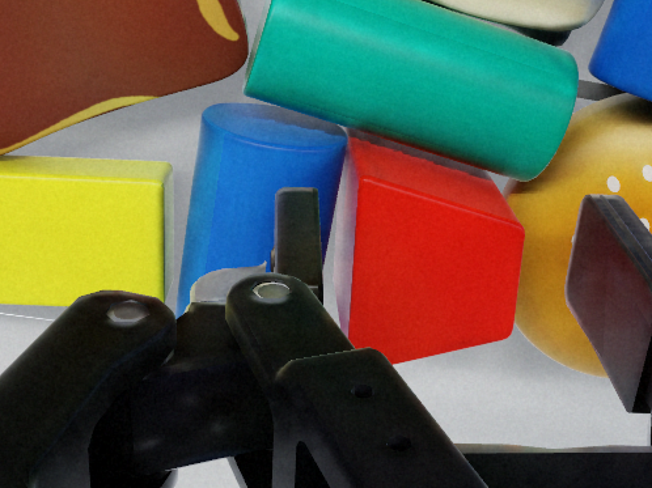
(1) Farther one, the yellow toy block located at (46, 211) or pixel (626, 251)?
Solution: yellow toy block located at (46, 211)
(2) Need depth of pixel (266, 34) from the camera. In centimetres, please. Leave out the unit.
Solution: 16.9
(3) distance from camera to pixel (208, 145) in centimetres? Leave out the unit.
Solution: 18.4
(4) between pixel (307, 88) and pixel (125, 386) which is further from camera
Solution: pixel (307, 88)
